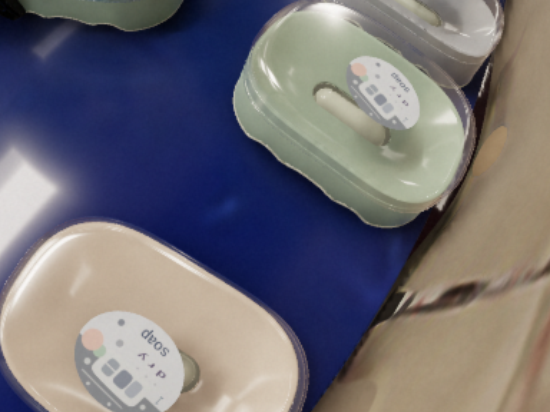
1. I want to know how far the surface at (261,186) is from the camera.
22.7 centimeters.
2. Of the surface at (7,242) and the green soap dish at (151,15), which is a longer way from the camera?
The green soap dish at (151,15).
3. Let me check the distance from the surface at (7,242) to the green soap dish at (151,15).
16.4 centimeters.
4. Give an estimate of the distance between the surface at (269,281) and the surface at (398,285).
8.3 centimeters.
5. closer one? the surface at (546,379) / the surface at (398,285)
The surface at (546,379).
